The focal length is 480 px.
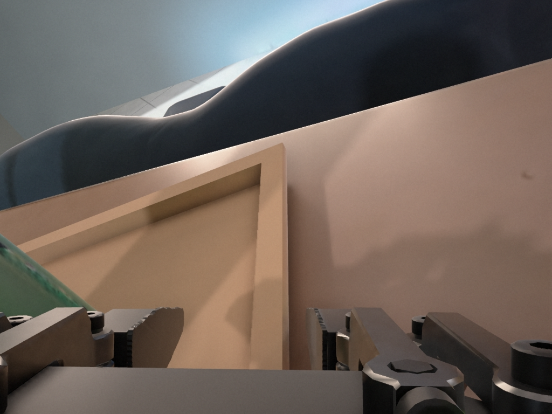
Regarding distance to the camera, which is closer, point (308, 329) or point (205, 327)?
point (308, 329)

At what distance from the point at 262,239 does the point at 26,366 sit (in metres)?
0.125

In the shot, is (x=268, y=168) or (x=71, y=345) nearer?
(x=71, y=345)

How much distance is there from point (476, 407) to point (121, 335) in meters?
0.074

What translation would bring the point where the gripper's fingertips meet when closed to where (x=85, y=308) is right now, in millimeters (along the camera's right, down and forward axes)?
(-58, -2, 10)

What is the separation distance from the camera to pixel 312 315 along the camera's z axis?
0.437 feet

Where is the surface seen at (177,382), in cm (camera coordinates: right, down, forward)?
(-1.4, 2.5, 6.7)

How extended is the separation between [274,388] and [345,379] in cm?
1.1

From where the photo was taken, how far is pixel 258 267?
176 millimetres

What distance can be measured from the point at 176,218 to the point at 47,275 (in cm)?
8.6

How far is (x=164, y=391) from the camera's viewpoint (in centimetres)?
6.4

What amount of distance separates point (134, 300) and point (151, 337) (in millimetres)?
94

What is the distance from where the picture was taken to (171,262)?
21.8cm

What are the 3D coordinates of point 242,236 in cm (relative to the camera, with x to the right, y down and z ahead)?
(-1.5, 1.3, 20.9)

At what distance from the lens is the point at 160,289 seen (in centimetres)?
20.7

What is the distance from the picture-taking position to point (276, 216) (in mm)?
193

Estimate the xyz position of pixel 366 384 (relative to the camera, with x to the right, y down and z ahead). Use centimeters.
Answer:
(1.0, 2.0, 5.3)

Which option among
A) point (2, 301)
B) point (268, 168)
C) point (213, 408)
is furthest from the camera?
point (268, 168)

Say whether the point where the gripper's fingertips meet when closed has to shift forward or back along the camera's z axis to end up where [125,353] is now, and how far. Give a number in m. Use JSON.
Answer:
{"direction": "back", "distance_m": 0.060}

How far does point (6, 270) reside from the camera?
0.144 metres

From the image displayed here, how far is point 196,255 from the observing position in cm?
21.3

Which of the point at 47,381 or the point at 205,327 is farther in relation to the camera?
the point at 205,327

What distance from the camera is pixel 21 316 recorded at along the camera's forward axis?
0.096m

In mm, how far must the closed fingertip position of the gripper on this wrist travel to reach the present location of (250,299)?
15

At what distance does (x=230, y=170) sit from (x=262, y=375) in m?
0.173

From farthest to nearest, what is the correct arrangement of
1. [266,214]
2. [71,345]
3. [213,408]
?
[266,214], [71,345], [213,408]

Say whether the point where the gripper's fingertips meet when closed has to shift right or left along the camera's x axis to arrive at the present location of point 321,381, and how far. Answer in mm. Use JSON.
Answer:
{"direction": "right", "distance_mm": 17}
